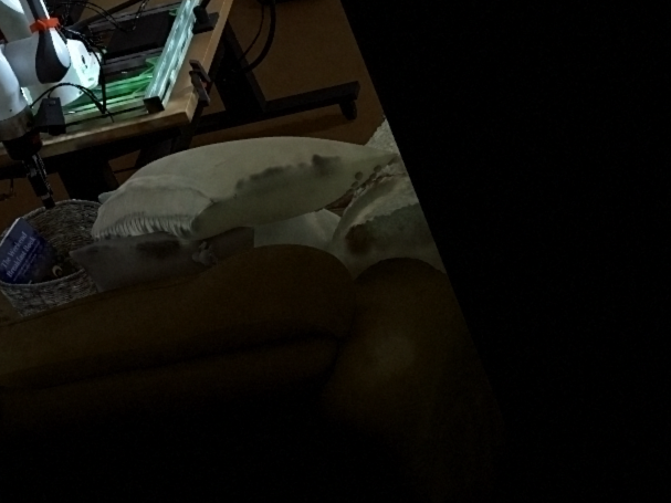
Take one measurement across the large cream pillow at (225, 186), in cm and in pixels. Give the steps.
True size ≈ 59.2 cm
Edge pixels: (97, 217), (383, 150)
Size in the image = √((383 − 97)² + (217 − 150)²) = 294 px
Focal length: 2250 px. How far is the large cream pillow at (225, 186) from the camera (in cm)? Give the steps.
Depth = focal length × true size / size in the image = 2250 × 59.2 / 294 = 453.1 cm
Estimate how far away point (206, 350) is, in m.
3.99
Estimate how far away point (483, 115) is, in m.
3.24
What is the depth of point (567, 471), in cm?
360.3
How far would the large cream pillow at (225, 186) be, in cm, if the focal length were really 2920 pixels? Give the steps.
Depth = focal length × true size / size in the image = 2920 × 59.2 / 294 = 588.0 cm
